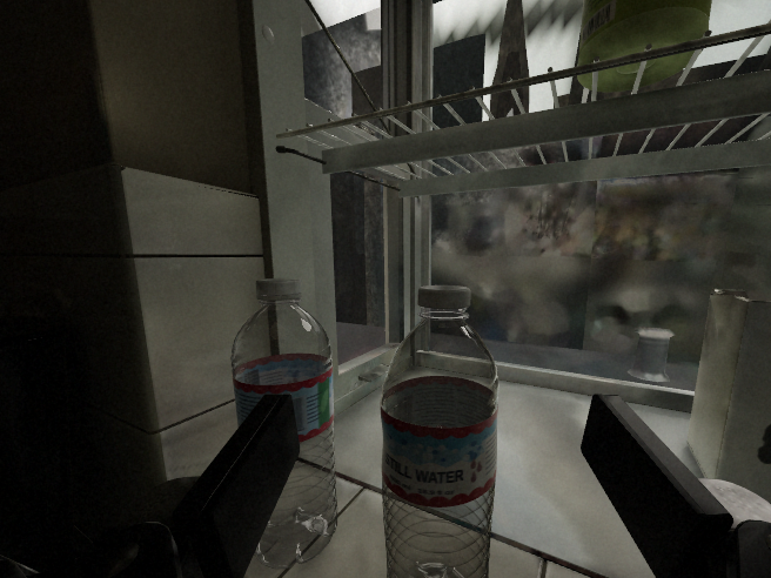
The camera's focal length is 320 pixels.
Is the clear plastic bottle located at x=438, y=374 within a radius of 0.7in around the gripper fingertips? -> no
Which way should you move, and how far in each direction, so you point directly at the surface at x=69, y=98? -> 10.0in to the left; 4.8in up
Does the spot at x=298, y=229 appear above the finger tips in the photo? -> yes
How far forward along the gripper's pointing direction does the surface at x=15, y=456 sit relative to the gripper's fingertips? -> 3.6in
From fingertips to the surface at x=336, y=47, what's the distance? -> 15.9in
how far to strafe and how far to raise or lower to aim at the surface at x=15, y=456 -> 11.8in to the left; 4.7in down
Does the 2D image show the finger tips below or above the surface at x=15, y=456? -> above
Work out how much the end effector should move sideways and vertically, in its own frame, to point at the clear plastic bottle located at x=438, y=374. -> 0.2in to the right; 0.7in down
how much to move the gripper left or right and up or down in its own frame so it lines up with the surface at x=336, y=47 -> 3.6in to the left; 7.9in up
